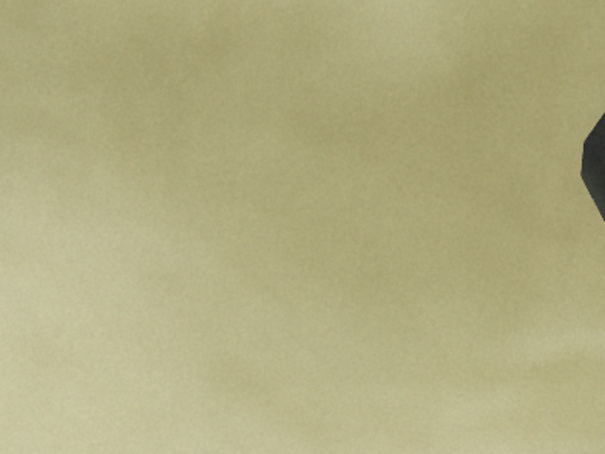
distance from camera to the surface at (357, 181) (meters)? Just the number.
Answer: 0.186
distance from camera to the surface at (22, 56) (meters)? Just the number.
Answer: 0.178
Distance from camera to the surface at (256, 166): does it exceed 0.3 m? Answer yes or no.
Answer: no
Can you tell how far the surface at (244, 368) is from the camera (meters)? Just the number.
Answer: 0.198
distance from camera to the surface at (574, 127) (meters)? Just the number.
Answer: 0.182
